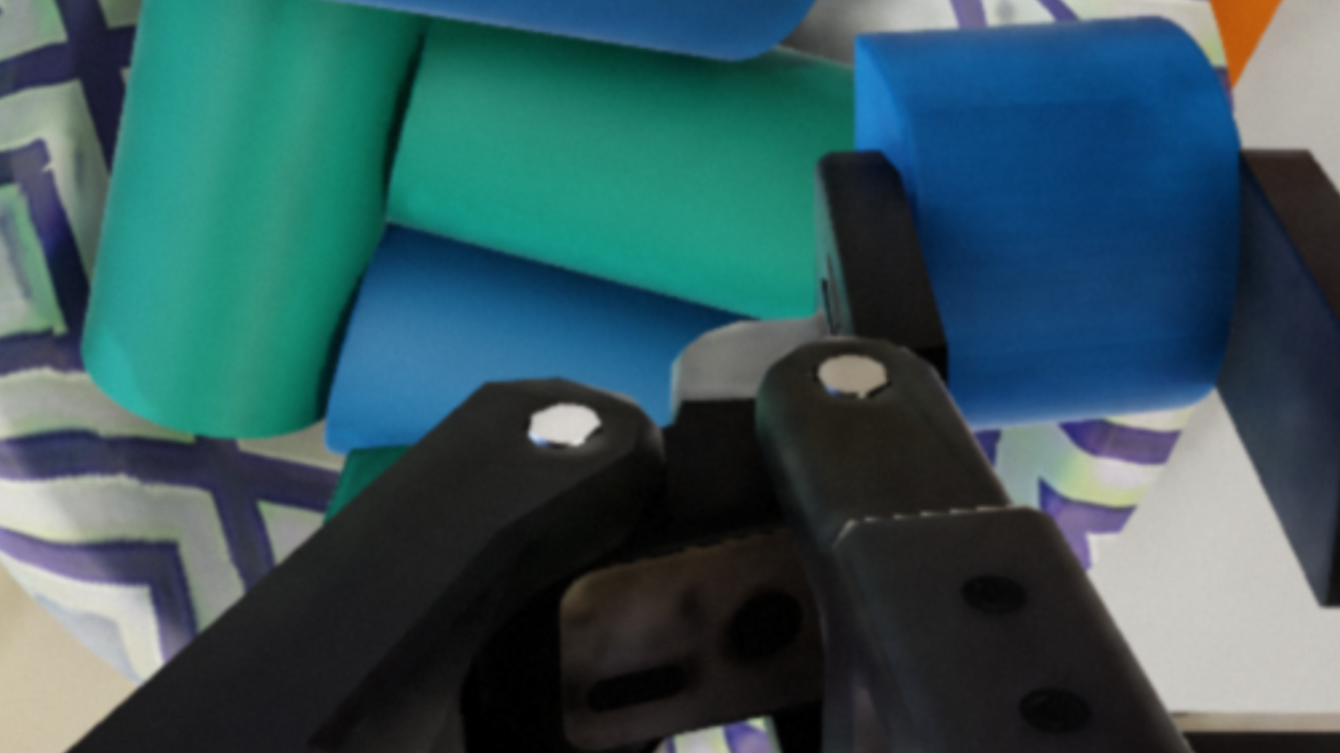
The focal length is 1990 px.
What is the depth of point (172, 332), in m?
0.22
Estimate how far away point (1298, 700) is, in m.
0.28
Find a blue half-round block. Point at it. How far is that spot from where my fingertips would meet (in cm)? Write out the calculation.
Where the fingertips would meet: at (1050, 246), depth ≈ 17.3 cm
Blue half-round block: at (1037, 150), depth ≈ 16.3 cm
Ahead = object depth - fingertip depth = 16.3 - 17.3 = -1.0 cm
Right of the fingertips ≈ -0.3 cm
Down from the fingertips ≈ -0.8 cm
Distance = √(ahead² + right² + down²) = √((-1.0)² + (-0.3)² + (-0.8)²) = 1.3 cm
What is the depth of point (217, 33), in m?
0.20
